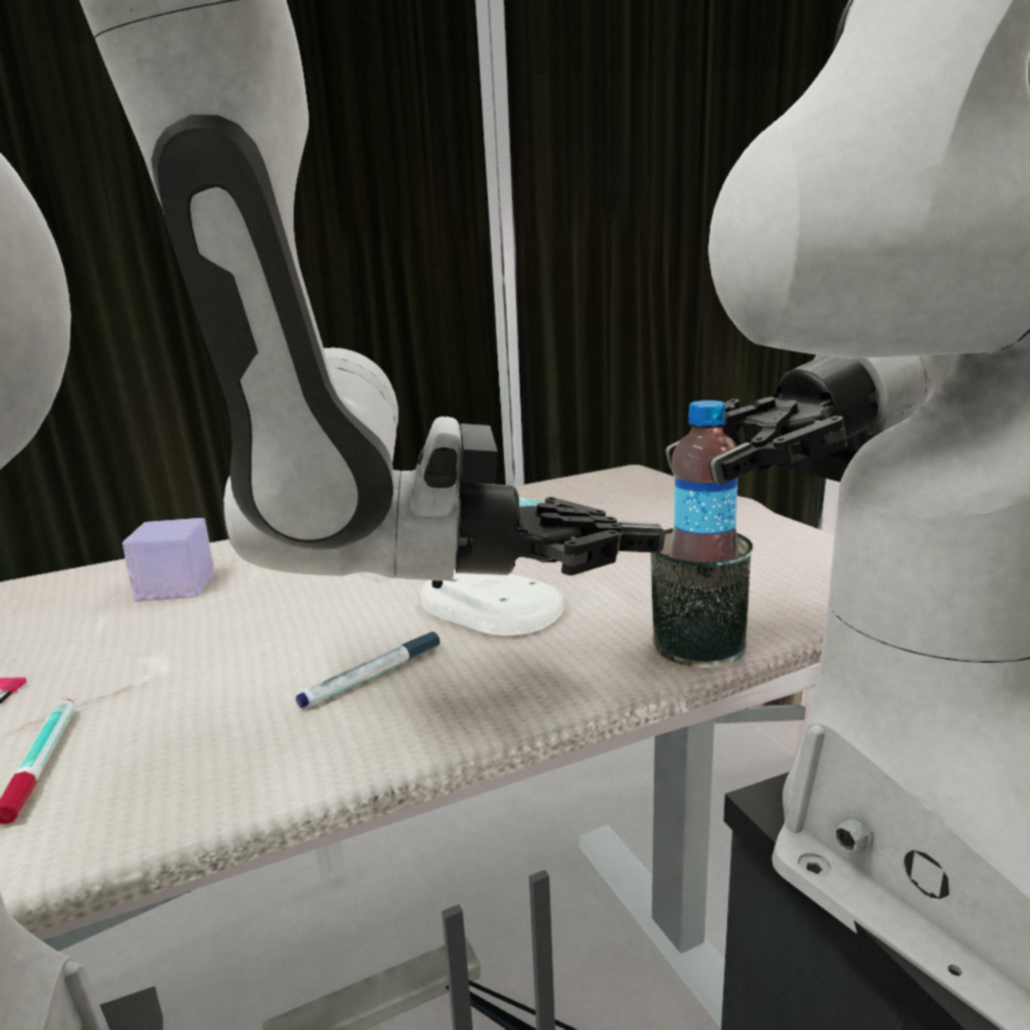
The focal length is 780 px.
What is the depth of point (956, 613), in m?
0.36
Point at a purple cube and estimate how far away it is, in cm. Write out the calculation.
Location: (171, 554)
Edges: (125, 563), (212, 556)
Span in pixels = √((212 - 125)² + (563 - 556)²) = 87 px
Real span ≈ 9.5 cm
Distance = focal length × real span / span in pixels = 780 × 9.5 / 87 = 85.2 cm
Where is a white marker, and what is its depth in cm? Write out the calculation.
Location: (327, 688)
Edges: (296, 703), (408, 651)
Span in pixels = √((408 - 296)² + (703 - 651)²) = 123 px
Real span ≈ 10.7 cm
Distance = focal length × real span / span in pixels = 780 × 10.7 / 123 = 67.9 cm
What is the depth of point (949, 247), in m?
0.30
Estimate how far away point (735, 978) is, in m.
0.54
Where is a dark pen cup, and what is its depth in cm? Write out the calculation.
Location: (673, 643)
Edges: (651, 595), (748, 601)
Span in pixels = √((748 - 651)² + (601 - 595)²) = 97 px
Real span ≈ 8.2 cm
Distance = focal length × real span / span in pixels = 780 × 8.2 / 97 = 65.9 cm
